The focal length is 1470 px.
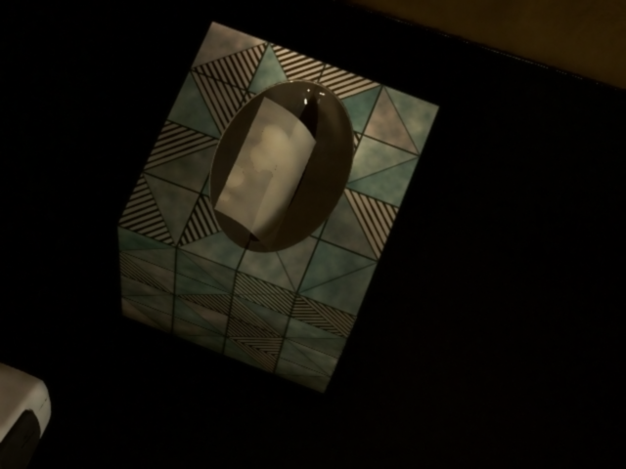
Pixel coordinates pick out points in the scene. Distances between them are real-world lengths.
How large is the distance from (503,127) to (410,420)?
17.5 cm

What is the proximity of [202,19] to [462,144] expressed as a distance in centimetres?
15.9

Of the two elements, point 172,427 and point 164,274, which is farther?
point 172,427

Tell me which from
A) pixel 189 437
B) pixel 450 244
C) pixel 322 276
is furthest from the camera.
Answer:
pixel 450 244

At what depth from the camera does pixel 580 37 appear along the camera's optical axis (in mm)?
797

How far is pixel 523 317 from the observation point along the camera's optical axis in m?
0.77

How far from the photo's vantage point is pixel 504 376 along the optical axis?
761 mm

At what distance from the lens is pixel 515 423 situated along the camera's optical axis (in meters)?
0.75

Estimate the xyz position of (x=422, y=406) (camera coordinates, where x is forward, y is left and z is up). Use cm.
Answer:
(75.1, -5.6, -8.8)

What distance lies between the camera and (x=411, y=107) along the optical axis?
0.66 meters

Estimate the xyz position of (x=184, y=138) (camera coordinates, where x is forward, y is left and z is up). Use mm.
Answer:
(648, 57, 42)

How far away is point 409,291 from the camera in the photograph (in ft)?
2.53

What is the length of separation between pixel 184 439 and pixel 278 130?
17.2 centimetres

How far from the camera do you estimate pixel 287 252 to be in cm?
63.4

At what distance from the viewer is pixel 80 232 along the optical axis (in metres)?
0.76

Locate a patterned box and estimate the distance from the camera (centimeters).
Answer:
[303,187], 65.9 centimeters

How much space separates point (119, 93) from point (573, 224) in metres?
0.26

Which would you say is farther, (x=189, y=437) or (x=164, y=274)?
(x=189, y=437)
